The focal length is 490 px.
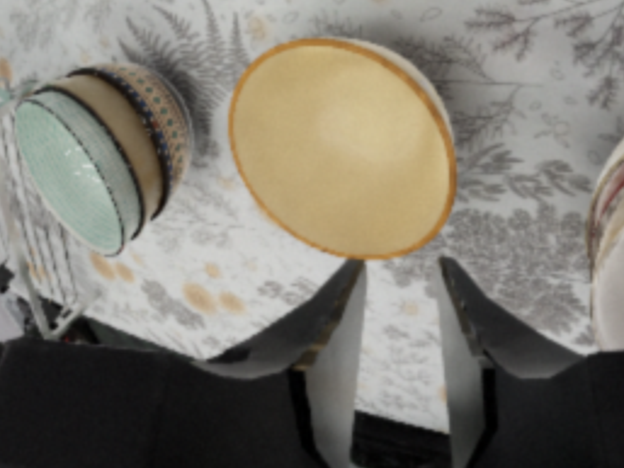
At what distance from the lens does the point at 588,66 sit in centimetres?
19.7

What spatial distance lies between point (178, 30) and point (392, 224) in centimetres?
19.0

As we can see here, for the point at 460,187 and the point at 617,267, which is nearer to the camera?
the point at 617,267

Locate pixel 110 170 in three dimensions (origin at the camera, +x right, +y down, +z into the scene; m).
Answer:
(-0.108, -0.034, 0.247)

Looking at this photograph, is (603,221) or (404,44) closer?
(603,221)

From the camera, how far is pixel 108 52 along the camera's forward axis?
0.337 m

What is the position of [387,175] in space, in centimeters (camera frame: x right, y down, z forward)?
(4.1, -3.3, 26.8)

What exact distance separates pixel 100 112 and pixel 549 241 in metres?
0.265

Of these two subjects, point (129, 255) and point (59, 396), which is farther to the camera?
point (129, 255)

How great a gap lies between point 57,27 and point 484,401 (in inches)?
16.51

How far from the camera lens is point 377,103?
10.06 inches

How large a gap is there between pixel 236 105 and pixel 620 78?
187 millimetres

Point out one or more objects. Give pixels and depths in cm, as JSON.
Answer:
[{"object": "pale green bowl", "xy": [74, 187], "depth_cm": 32.7}, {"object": "patterned bowl", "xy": [156, 95], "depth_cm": 27.9}, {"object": "cream bowl", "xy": [387, 144], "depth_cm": 26.7}]

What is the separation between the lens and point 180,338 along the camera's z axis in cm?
53.7

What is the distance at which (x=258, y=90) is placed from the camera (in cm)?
23.6

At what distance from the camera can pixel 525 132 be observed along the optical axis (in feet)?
0.764

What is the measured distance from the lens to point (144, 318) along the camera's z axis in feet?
1.813

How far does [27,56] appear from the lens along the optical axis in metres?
0.386
